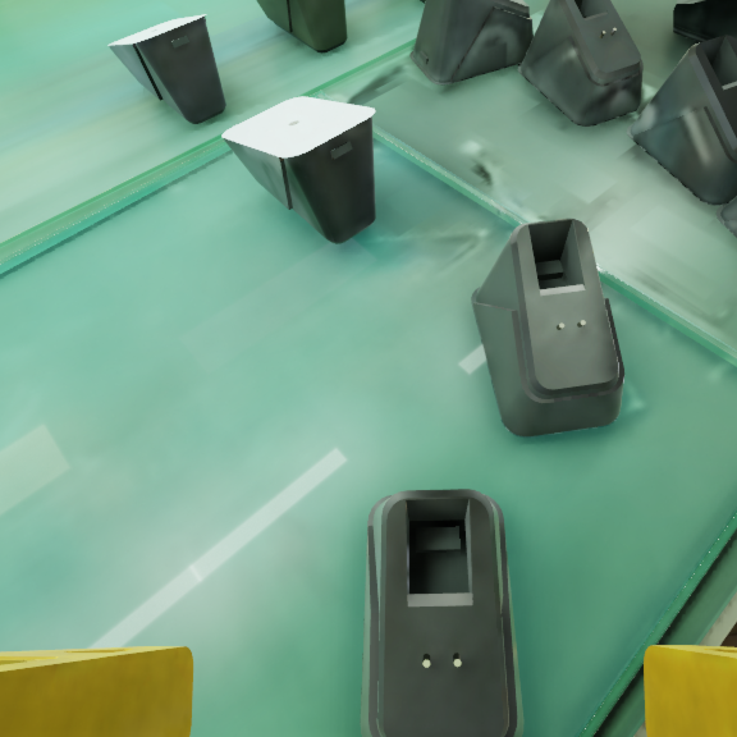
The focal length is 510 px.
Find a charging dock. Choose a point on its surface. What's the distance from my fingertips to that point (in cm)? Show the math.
Where the fingertips would meet: at (414, 689), depth ≈ 7.3 cm
Charging dock: at (426, 604), depth ≈ 11.3 cm
Ahead = object depth − fingertip depth = 11.3 − 7.3 = 4.0 cm
Right of the fingertips ≈ 0.2 cm
Down from the fingertips ≈ 0.7 cm
Straight-line distance = √(ahead² + right² + down²) = √(4.0² + 0.2² + 0.7²) = 4.1 cm
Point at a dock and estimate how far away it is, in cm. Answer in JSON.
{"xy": [690, 122], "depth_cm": 23.0}
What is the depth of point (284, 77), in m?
0.321
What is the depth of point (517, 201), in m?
0.239
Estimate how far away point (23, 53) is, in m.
0.348
